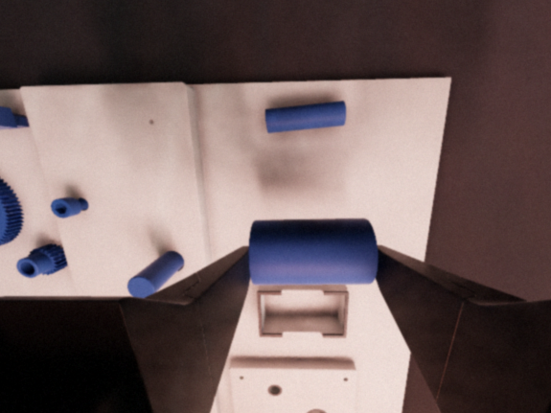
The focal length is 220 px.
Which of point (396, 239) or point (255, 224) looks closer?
point (255, 224)

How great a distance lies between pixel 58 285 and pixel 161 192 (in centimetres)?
13.6

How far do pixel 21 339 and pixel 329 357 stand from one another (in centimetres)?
20.9

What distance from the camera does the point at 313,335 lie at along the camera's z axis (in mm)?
187

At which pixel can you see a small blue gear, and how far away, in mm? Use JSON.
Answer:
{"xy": [28, 265], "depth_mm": 174}

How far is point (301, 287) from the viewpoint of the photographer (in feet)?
0.53

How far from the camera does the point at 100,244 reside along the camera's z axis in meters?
0.17

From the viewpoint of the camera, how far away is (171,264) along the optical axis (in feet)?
0.50

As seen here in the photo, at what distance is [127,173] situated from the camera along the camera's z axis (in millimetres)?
154

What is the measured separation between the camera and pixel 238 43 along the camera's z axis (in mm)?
149

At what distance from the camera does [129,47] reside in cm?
15.5

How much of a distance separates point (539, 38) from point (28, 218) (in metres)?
0.38

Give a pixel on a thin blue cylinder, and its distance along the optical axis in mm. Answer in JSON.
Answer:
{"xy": [304, 116], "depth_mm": 136}

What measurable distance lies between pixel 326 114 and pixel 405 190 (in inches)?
3.12

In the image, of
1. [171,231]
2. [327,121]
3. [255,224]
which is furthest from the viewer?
[171,231]

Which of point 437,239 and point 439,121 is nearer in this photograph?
point 439,121

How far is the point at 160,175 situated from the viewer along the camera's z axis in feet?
0.50

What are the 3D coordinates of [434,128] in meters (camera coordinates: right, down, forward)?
(0.108, -0.052, 0.144)

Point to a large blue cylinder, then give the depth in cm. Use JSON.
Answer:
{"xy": [270, 258], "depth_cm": 9.8}

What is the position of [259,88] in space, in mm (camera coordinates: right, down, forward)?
(-9, -78, 148)
